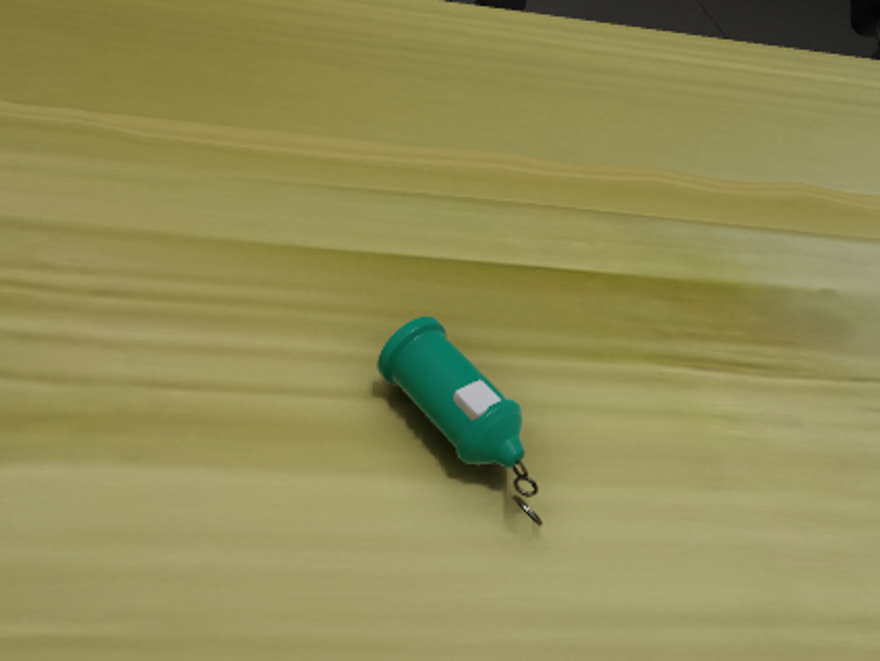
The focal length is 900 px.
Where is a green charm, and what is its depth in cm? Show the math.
Position in the image: (471, 429)
Edge pixels: (394, 333), (527, 471)
Size in pixels = √((527 − 394)² + (471 − 333)²) = 192 px
True size ≈ 4.3 cm
Depth = focal length × true size ÷ size in pixels = 900 × 4.3 ÷ 192 = 20.2 cm
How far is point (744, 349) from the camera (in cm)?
25.8
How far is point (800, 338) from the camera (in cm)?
26.6
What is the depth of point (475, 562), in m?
0.188
